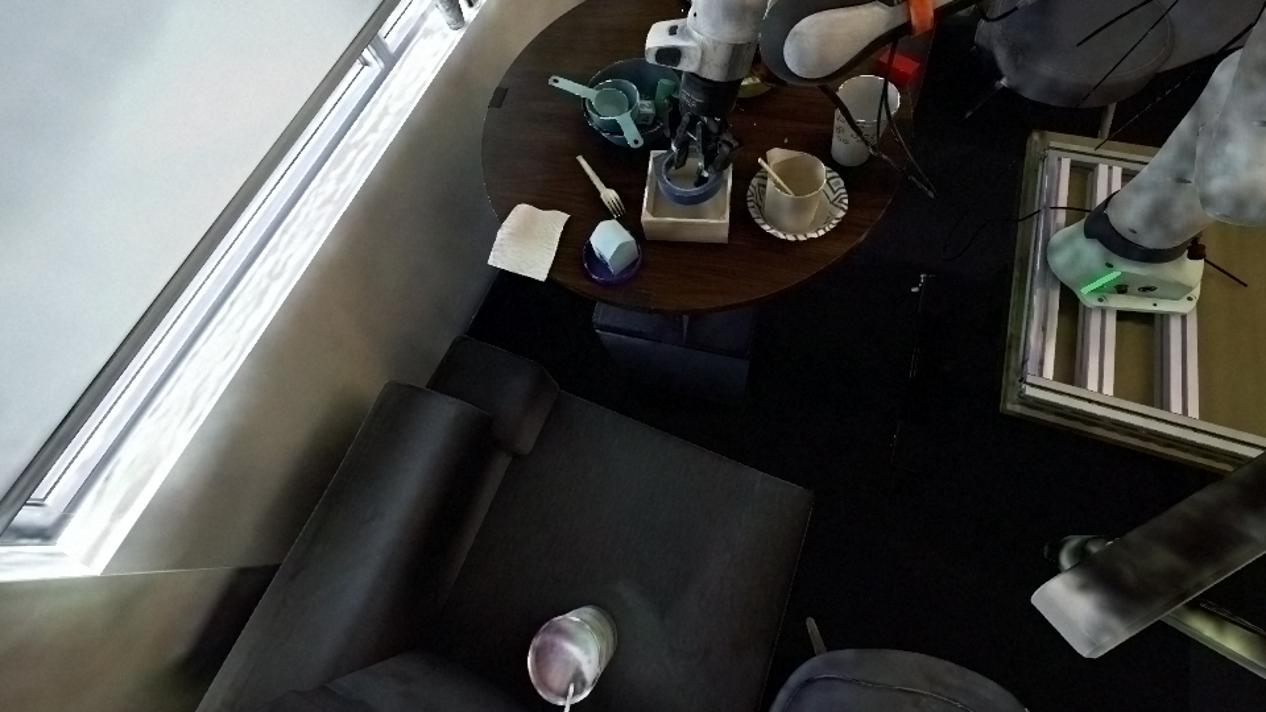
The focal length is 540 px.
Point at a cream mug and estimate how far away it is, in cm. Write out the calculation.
Pixel: (782, 208)
Edge pixels: (794, 231), (796, 151)
Apparent size = sqrt((796 - 794)^2 + (231 - 151)^2) = 80 px
Real size ≈ 12.1 cm
Distance from the camera = focal length * real size / apparent size = 540 * 12.1 / 80 = 81.7 cm
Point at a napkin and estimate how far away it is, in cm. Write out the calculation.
Pixel: (513, 247)
Edge pixels: (517, 272), (538, 209)
Apparent size = sqrt((538 - 517)^2 + (272 - 209)^2) = 66 px
Real size ≈ 11.7 cm
Distance from the camera = focal length * real size / apparent size = 540 * 11.7 / 66 = 95.7 cm
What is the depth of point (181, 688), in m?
1.200
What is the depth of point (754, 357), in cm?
180.8
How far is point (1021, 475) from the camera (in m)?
1.561
